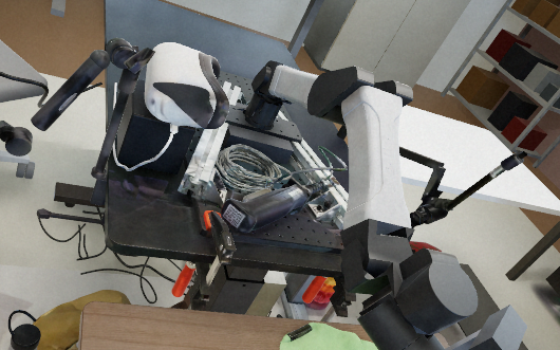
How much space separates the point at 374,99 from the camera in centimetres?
62.9

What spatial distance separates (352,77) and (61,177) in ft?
4.833

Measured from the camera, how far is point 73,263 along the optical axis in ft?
5.023

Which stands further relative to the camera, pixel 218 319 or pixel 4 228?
pixel 4 228

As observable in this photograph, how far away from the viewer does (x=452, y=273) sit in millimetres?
479

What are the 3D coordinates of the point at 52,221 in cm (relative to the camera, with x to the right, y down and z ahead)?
(-75.2, 15.3, 162.3)

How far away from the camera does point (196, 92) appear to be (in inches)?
28.47

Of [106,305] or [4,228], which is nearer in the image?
[106,305]

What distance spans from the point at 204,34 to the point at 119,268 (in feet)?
2.572

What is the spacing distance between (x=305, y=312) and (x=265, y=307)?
174mm

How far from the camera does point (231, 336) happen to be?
0.700 m

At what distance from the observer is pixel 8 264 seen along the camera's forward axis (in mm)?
1429

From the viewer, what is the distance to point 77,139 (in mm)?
2009

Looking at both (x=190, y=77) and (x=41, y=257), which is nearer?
(x=190, y=77)

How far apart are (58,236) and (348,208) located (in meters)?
1.275

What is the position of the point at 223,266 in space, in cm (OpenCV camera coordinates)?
(-10.7, 17.4, 94.1)

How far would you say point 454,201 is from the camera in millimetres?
1012
